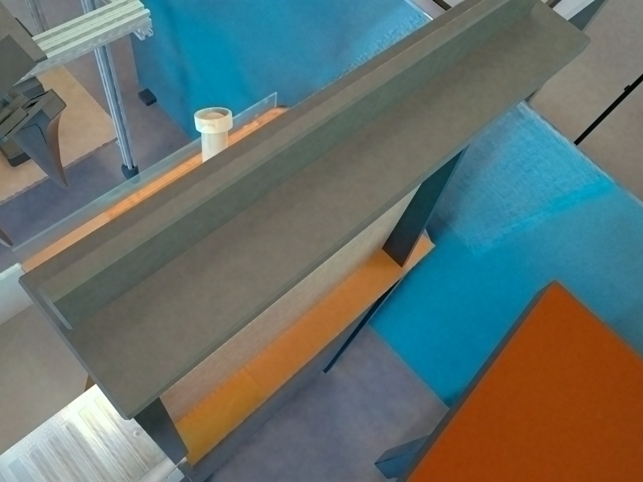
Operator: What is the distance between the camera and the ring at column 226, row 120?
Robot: 55.8 cm
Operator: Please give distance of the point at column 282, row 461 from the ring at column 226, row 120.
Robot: 74.0 cm
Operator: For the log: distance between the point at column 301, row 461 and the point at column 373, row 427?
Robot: 16.5 cm
